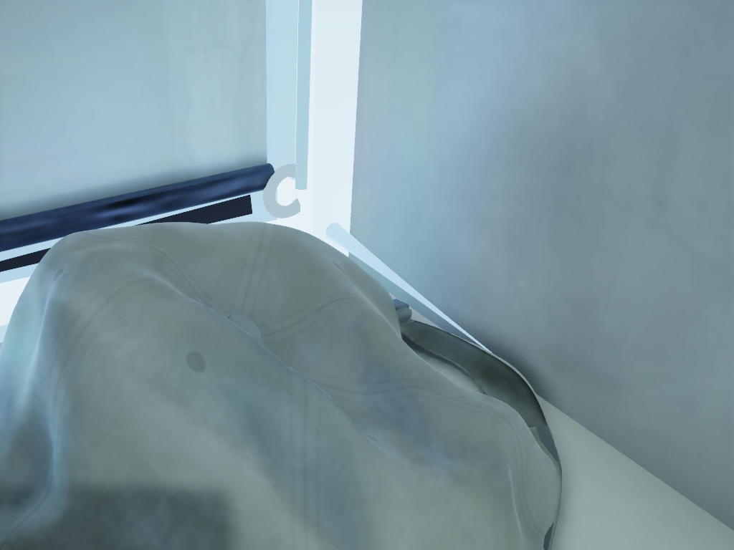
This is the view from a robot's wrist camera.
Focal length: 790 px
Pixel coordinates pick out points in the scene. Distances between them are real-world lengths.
Going straight from the spot at pixel <647, 39> to the spot at pixel <247, 304> covers 165 millimeters.
The range from the camera to the spot at pixel <604, 244> is 298 millimeters.
Of the spot at pixel <247, 304> and the spot at pixel <36, 428>, the one sitting further away is the spot at pixel <247, 304>.
The camera is separated from the spot at pixel <229, 172> by 441 millimeters.
Between the spot at pixel <356, 276> and the spot at pixel <333, 435>, the one that comes first in depth is the spot at pixel <333, 435>.
